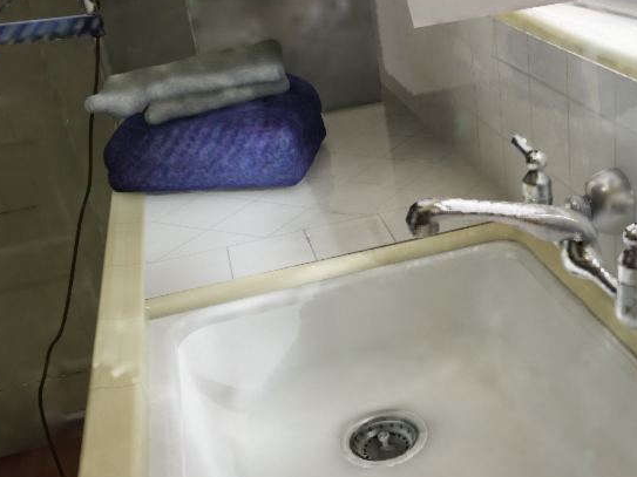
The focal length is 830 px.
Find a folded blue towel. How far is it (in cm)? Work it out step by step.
Pixel: (231, 158)
Edge pixels: (108, 171), (323, 121)
Apparent size = √((323 - 108)² + (171 - 121)²) = 221 px
Real size ≈ 36.2 cm
Depth = focal length × real size / apparent size = 830 × 36.2 / 221 = 136.0 cm
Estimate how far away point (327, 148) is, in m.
1.483
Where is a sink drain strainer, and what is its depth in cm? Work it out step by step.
Pixel: (388, 435)
Edge pixels: (353, 446), (415, 434)
Apparent size = √((415 - 353)² + (446 - 434)²) = 63 px
Real size ≈ 7.9 cm
Depth = focal length × real size / apparent size = 830 × 7.9 / 63 = 104.1 cm
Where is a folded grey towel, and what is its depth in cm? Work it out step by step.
Pixel: (170, 81)
Edge pixels: (85, 110), (283, 65)
Apparent size = √((283 - 85)² + (110 - 65)²) = 203 px
Real size ≈ 34.8 cm
Depth = focal length × real size / apparent size = 830 × 34.8 / 203 = 142.3 cm
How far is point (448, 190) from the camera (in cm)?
124.7
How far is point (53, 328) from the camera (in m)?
2.186
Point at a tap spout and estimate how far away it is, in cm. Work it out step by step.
Pixel: (427, 222)
Edge pixels: (405, 217), (591, 222)
Apparent size = √((591 - 405)² + (222 - 217)²) = 186 px
Real size ≈ 16.3 cm
Depth = focal length × real size / apparent size = 830 × 16.3 / 186 = 72.7 cm
